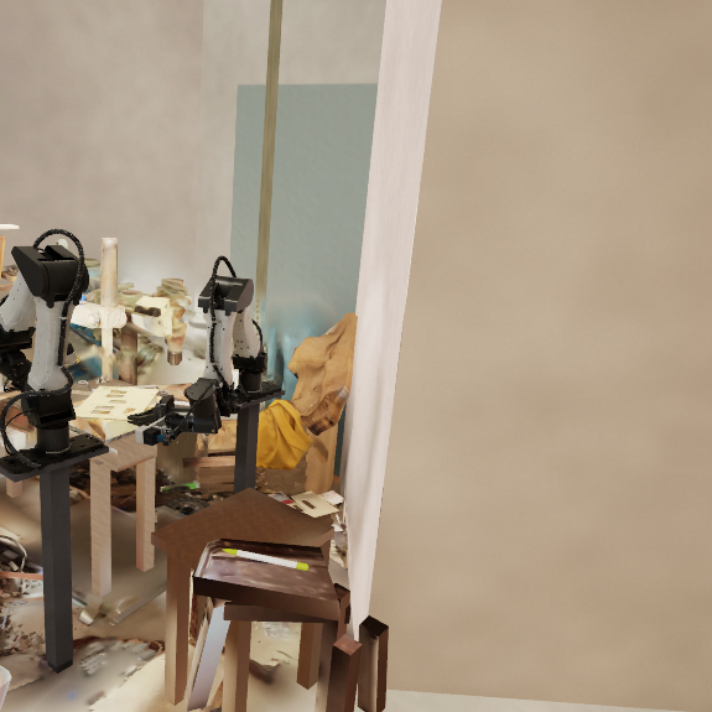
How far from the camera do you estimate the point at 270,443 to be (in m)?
2.154

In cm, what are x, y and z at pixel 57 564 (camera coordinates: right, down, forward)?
(-63.2, 44.0, 136.7)

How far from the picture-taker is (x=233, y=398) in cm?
150.8

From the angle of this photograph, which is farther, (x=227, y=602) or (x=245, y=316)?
(x=245, y=316)

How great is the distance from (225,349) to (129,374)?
788 mm

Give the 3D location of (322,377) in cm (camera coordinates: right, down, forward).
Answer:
(-11.4, 7.1, 223.0)

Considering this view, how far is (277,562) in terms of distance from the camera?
1.002 metres

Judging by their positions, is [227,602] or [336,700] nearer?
[336,700]

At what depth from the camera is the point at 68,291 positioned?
120.5cm

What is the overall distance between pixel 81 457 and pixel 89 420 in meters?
0.162

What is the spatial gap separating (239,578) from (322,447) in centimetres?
133.3

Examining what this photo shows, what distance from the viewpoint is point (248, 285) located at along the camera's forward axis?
1504 millimetres

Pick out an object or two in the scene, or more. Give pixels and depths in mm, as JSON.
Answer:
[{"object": "brown crumpled cloth", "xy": [321, 378], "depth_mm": 2231}, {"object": "cream panel", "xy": [143, 399], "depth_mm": 1591}]

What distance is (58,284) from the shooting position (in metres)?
1.176

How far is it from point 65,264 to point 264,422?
108.5 cm

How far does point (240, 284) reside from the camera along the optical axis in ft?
4.910

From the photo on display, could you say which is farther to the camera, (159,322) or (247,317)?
(159,322)

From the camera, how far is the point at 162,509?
6.485 ft
